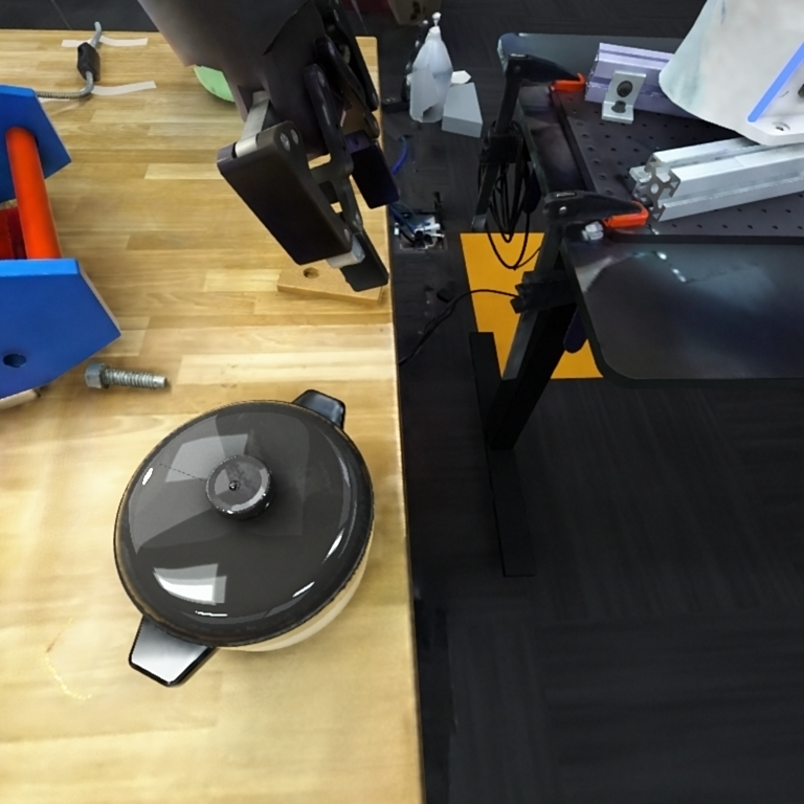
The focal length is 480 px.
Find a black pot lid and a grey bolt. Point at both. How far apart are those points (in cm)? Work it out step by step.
Black pot lid: pixel (292, 518), depth ≈ 22.3 cm
Grey bolt: pixel (94, 375), depth ≈ 33.3 cm
Gap in the image plane ≈ 17.9 cm
Depth gap = 33.3 - 22.3 = 11.0 cm
Distance = sqrt(gap in the image plane^2 + depth gap^2) = sqrt(17.9^2 + 11.0^2) = 21.0 cm
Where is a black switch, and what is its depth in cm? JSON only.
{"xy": [87, 63], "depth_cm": 56.9}
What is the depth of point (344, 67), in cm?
22.6
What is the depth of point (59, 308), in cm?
29.7
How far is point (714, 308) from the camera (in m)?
0.418
